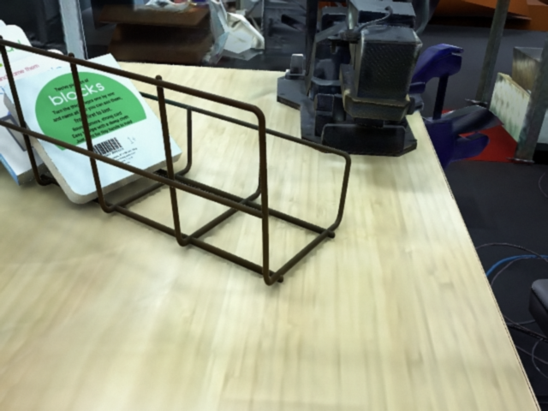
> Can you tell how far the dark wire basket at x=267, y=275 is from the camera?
Maybe 309 mm.
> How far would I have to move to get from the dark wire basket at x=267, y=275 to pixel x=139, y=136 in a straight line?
Straight line: 170 mm.
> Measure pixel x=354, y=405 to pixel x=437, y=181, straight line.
approx 244 mm
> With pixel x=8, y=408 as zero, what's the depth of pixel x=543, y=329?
It's 162 mm farther away.
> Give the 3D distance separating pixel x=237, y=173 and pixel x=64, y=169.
Roughly 131 mm.
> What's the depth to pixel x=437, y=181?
I'd estimate 447 mm.
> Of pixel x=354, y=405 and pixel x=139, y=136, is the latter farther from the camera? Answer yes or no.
yes
